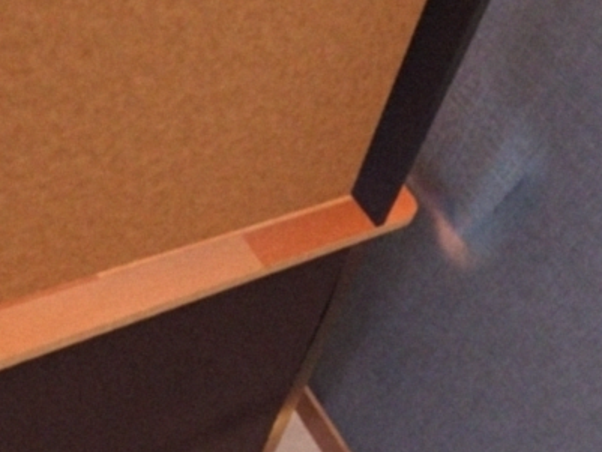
distance camera to the spot at (461, 350) - 70 centimeters
further back: the spot at (138, 356) or the spot at (451, 446) - the spot at (451, 446)
depth reading for the spot at (294, 135) - 50 centimeters
